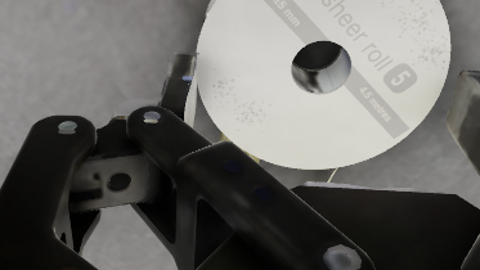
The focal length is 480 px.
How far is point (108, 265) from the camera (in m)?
0.227
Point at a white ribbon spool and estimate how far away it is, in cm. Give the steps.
Location: (364, 4)
Edges: (204, 20), (442, 86)
Size in the image = √((442 − 204)² + (86 − 20)²) = 247 px
Real size ≈ 8.1 cm
Depth = focal length × real size / size in the image = 480 × 8.1 / 247 = 15.7 cm
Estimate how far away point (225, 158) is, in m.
0.094
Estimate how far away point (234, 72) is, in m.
0.158
